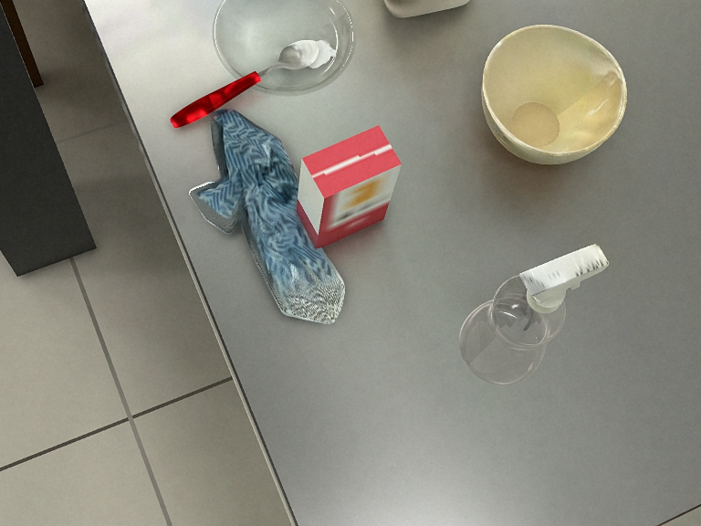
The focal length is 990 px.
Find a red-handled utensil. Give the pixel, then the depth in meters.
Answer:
[186, 116], 0.973 meters

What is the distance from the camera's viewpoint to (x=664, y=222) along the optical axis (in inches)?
39.10

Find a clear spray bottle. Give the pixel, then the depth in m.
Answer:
[503,350], 0.862 m

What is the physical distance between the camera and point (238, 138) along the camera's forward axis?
96.5 cm

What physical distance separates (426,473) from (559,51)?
1.452ft

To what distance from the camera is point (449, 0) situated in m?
1.028

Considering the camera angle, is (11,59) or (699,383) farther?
(11,59)

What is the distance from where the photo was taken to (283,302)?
0.914 metres

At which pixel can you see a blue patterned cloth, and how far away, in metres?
(281, 258), 0.921 metres

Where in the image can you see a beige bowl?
[559,111]

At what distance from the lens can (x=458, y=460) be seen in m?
0.888

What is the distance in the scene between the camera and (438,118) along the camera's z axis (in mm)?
1010

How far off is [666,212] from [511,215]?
162 millimetres

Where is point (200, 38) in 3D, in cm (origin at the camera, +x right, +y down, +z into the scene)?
(-15.4, -23.0, 101.6)

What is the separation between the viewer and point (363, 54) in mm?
1028

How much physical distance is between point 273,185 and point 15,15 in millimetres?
897

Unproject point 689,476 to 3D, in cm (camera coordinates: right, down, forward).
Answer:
(31.2, 19.6, 90.3)

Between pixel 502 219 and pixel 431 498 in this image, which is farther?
pixel 502 219

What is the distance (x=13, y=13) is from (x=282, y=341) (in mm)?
985

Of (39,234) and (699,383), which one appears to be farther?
(39,234)

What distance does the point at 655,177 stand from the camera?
1.010 m
